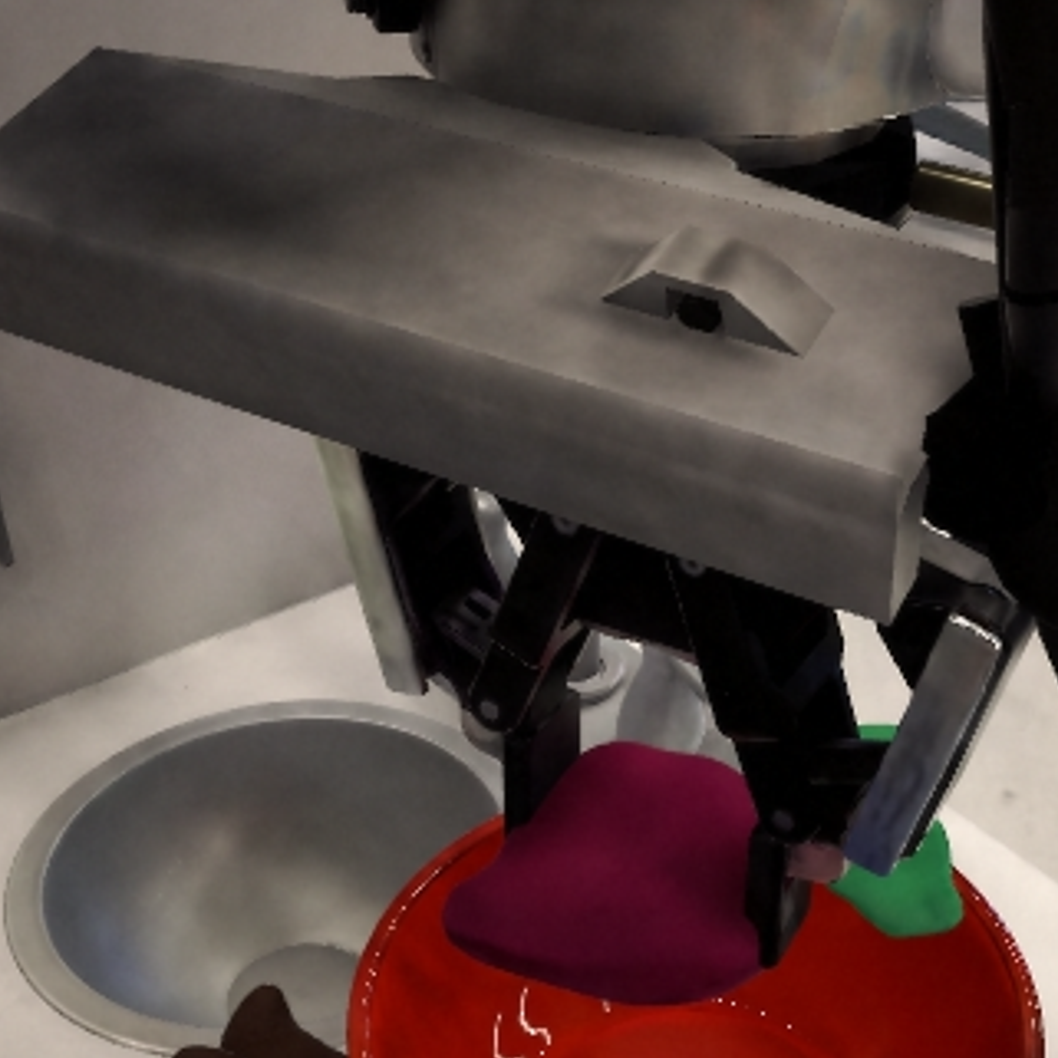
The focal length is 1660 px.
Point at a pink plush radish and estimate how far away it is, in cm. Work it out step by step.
Pixel: (614, 861)
Edges: (604, 742), (604, 1005)
Apparent size = 1005 - 742 = 263 px
True size ≈ 5.7 cm
Depth = focal length * true size / apparent size = 1660 * 5.7 / 263 = 36.0 cm
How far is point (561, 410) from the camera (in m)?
0.174
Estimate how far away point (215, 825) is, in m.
0.587
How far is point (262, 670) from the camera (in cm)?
61.0
